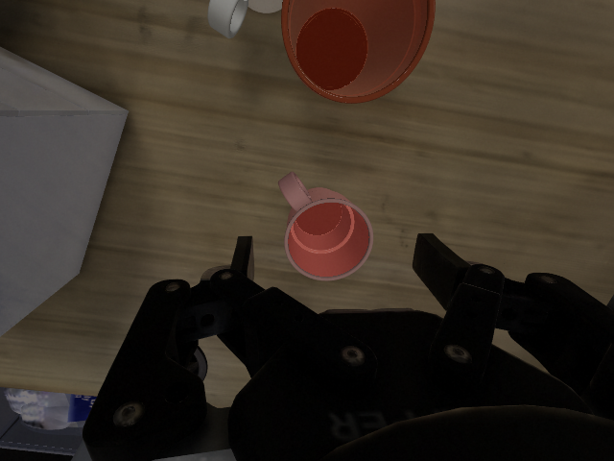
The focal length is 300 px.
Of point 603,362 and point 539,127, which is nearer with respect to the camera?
point 603,362

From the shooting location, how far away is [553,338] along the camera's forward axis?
120mm

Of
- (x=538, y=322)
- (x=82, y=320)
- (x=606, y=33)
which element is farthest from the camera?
(x=82, y=320)

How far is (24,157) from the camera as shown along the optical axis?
143 millimetres

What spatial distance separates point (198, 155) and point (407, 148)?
0.175 m

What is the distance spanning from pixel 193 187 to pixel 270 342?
195 mm

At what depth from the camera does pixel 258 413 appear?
0.065m

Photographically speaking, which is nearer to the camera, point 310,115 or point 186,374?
point 186,374

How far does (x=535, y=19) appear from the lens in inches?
9.19

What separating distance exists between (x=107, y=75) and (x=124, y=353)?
0.232m

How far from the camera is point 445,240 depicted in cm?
29.5

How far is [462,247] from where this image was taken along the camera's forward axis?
0.981ft

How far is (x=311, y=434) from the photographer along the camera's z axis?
0.061 meters

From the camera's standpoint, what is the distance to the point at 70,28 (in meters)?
0.206

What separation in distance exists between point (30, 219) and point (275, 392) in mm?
191

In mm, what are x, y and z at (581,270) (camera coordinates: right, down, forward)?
(271, 39, 320)

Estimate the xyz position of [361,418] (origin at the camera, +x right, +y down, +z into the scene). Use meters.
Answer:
(0.011, 0.040, 0.065)

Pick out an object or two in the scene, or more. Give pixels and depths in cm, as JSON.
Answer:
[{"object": "pink mug", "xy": [330, 224], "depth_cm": 27.6}]
